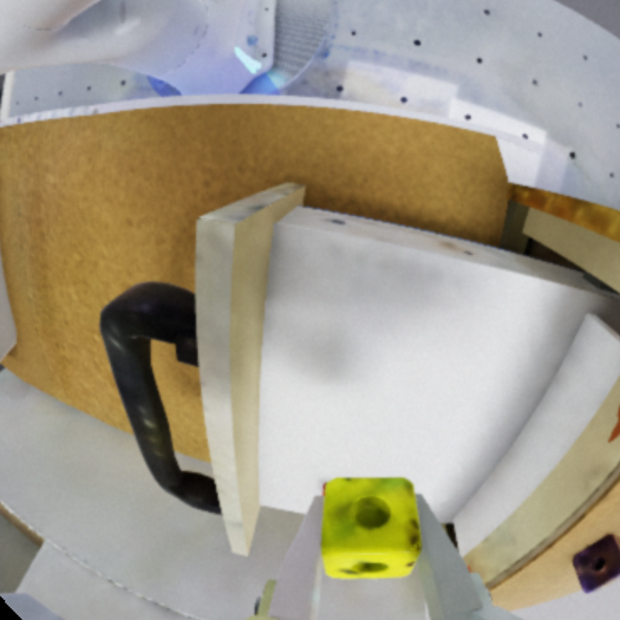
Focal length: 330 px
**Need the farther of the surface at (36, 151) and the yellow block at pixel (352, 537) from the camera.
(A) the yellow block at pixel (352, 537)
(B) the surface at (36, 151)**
B

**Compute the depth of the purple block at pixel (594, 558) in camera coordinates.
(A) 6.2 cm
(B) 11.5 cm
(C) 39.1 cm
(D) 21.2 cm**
B

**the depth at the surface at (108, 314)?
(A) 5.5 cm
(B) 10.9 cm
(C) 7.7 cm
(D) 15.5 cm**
D

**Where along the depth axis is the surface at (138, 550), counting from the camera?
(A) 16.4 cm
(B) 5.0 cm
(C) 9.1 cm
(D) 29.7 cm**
D

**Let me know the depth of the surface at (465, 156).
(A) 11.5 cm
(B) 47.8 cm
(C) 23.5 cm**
C

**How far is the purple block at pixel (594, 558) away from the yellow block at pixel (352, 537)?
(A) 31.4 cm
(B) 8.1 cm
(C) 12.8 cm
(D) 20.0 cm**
D

